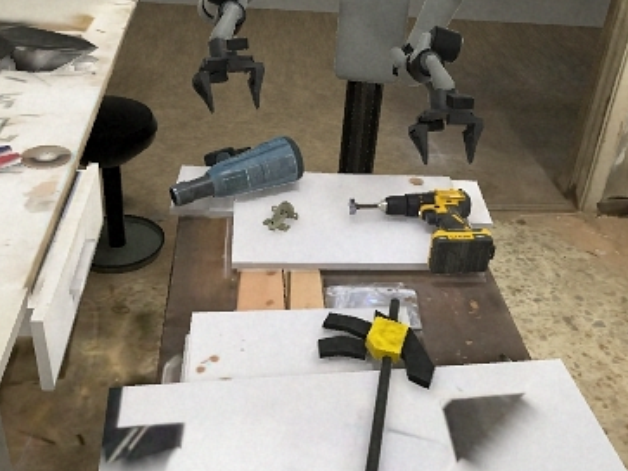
**Looking at this photo, what's the depth of the spot at pixel (326,267)?**
53.7 inches

**depth from camera for the yellow black bar clamp at (383,347)**
42.2 inches

**Is the white drawer at (76,213) more distant from the camera than 20 inches? Return a boolean.**
True

**Given 30 inches, is the dark grey angular block at (38,45) nearer the camera than that? Return a boolean.**
False

**How much distance separates the camera from the yellow black cordless drill at (448,245)?**
51.9 inches

